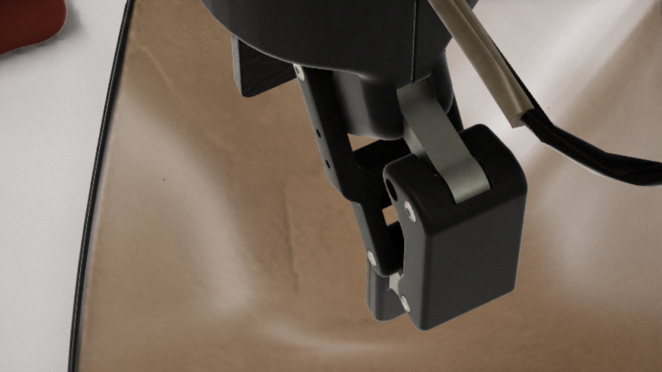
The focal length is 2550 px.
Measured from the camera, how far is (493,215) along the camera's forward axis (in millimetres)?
592

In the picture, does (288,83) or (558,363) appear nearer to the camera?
(558,363)

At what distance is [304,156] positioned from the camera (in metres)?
0.95

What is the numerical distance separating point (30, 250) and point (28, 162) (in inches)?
1.78

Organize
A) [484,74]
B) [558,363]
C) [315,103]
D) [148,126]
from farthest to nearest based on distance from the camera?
[148,126]
[558,363]
[315,103]
[484,74]

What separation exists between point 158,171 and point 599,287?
0.17 meters

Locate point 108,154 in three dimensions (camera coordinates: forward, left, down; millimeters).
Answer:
(926, 81, -11)

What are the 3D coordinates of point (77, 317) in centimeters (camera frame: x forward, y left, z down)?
(87.3, 8.7, 4.5)

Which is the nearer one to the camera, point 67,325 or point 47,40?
point 67,325

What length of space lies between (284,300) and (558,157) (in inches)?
4.53

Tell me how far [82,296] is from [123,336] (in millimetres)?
20

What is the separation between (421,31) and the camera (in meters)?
0.58

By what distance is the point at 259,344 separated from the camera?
0.90 m

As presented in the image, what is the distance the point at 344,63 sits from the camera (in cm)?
57.8

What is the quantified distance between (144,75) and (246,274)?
3.50 inches

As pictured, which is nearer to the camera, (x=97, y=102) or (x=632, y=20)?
(x=632, y=20)

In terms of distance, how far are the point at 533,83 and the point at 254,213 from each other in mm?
116

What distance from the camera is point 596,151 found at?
0.53m

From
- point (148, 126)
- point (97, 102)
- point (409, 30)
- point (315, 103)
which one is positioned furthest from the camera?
point (97, 102)

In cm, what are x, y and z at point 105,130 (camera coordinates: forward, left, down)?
(93.2, 8.2, -2.0)

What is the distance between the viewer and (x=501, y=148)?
0.59 meters

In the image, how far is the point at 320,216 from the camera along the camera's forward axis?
37.14 inches

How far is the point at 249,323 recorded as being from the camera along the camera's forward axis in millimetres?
905
